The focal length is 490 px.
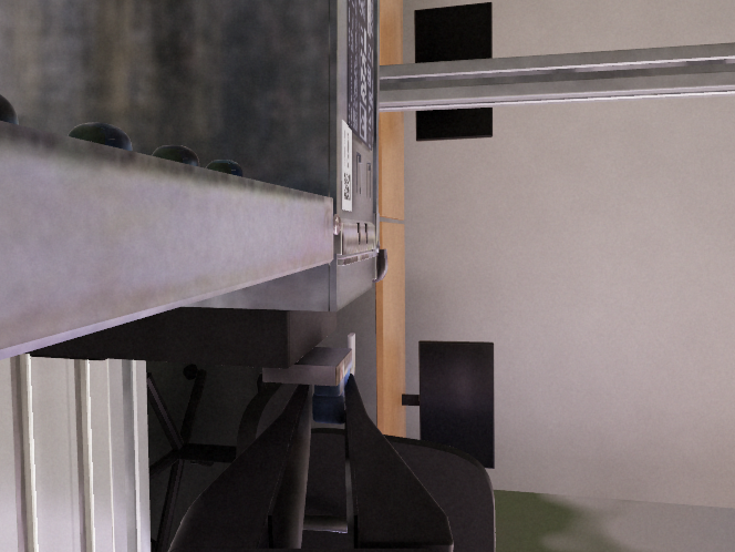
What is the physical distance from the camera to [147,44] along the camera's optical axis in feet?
0.471

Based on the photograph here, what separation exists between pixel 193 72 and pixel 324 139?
0.149 feet

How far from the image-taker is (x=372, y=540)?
11.0 centimetres

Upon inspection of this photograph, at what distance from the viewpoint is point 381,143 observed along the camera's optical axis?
177.5 cm

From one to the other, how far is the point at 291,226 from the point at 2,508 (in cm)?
23.7

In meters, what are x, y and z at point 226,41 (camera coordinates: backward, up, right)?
(-0.139, 0.068, -0.041)

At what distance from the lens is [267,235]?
0.282 ft

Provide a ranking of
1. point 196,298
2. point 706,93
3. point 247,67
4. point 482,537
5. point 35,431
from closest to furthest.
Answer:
point 196,298 < point 247,67 < point 35,431 < point 706,93 < point 482,537

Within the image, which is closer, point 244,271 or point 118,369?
point 244,271

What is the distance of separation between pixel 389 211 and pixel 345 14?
184.0cm

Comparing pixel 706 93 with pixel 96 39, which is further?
pixel 706 93

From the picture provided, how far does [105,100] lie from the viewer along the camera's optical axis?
14.7 cm

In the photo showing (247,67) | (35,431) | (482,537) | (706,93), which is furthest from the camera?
(482,537)

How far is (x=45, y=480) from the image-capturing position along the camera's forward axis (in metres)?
0.256

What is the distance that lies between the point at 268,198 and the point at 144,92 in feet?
0.289

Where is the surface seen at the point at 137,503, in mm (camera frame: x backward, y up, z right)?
(-336, -155, -157)

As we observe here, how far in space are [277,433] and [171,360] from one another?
4.0 centimetres

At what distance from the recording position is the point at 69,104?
150 mm

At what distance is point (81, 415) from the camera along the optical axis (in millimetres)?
290

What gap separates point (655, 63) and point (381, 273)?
11.53 inches

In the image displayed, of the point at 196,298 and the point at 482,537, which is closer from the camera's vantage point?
the point at 196,298

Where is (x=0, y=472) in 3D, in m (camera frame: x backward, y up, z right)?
(-0.229, -0.092, -0.172)

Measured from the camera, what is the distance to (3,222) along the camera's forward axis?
35 millimetres
